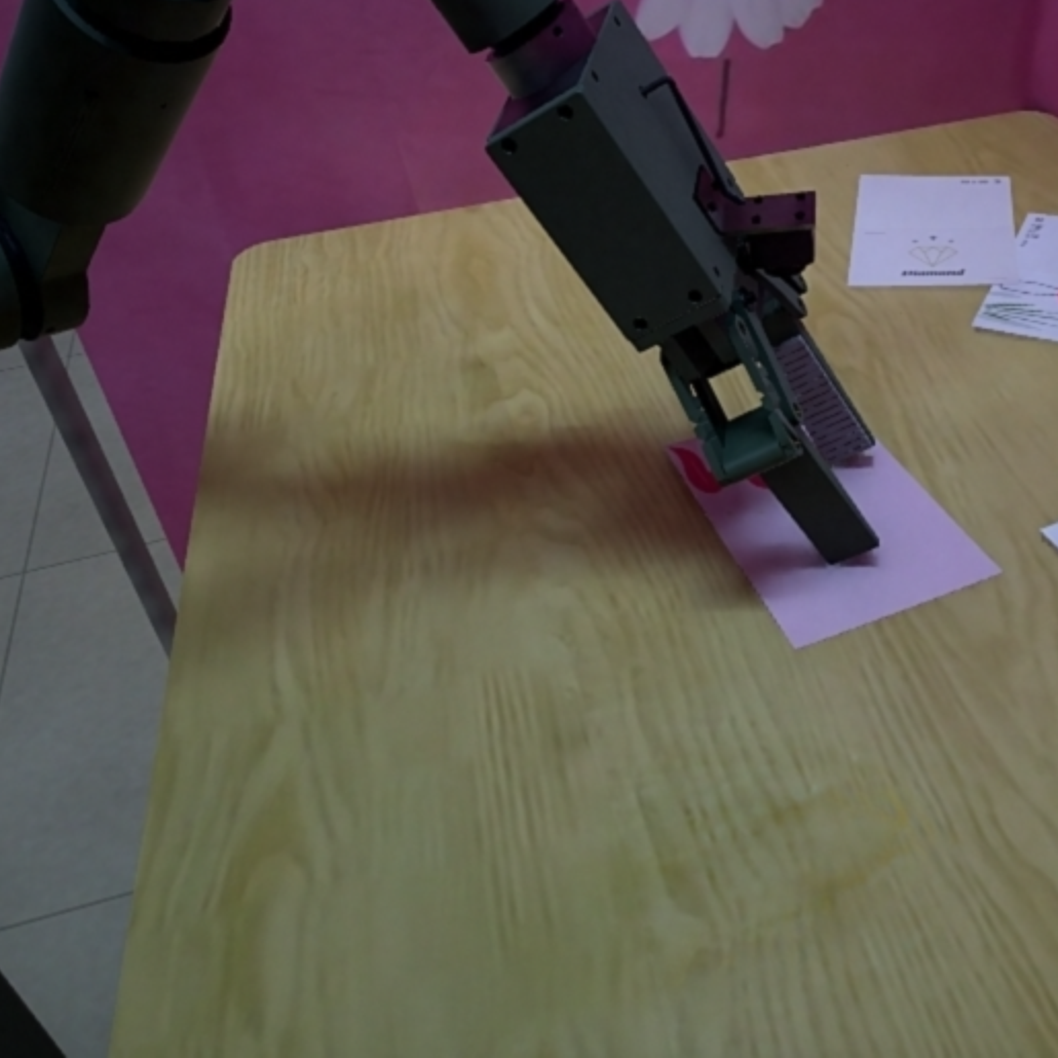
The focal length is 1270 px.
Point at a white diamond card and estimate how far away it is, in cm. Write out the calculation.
Position in the image: (896, 212)
Endpoints: (854, 230), (1014, 230)
Span in pixels = 1014 - 854 = 160 px
Real span: about 9.4 cm
Depth = focal length * real span / span in pixels = 1270 * 9.4 / 160 = 74.6 cm
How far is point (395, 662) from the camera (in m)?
0.510
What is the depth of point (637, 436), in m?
0.618
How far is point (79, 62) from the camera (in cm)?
42.4
